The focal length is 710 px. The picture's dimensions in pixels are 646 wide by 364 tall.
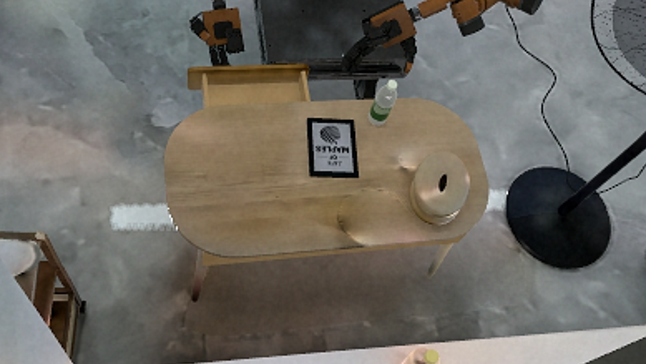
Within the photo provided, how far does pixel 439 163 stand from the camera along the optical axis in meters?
2.167

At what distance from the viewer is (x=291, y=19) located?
2502 millimetres

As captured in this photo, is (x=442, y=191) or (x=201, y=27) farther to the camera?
(x=201, y=27)

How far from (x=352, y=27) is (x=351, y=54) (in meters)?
0.314

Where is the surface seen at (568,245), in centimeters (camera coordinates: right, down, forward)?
(94.1, 24.1, 271.3)

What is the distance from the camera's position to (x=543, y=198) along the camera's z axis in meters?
2.780

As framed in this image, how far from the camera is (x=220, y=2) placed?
7.905ft

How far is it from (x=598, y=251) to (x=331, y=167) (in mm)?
1225

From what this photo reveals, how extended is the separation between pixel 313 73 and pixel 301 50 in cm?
11.3

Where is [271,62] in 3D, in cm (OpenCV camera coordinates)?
(-17.8, -41.3, 242.8)

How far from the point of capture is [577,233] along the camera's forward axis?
273.6cm

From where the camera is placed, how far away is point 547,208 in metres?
2.759

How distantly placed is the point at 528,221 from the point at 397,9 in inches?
41.17

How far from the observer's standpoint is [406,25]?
7.342 feet

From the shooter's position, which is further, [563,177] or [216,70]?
[563,177]

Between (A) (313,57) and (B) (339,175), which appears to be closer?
(B) (339,175)

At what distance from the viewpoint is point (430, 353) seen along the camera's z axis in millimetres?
1850
